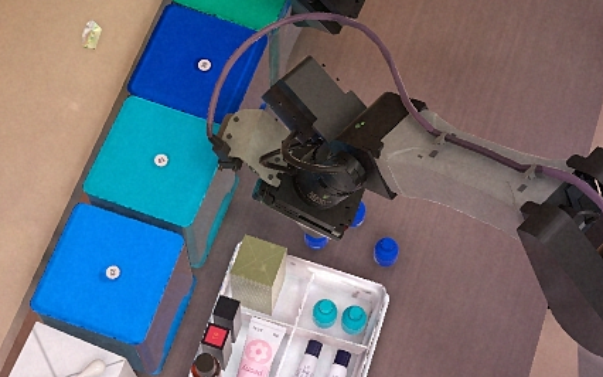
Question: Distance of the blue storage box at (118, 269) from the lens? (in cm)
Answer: Around 112.1 centimeters.

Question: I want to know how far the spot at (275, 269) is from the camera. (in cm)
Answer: 113.9 centimeters, roughly.

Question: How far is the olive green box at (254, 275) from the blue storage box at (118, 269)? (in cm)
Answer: Estimated: 13.4 centimeters.

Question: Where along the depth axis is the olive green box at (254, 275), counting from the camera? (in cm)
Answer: I'd estimate 113.6 centimeters.

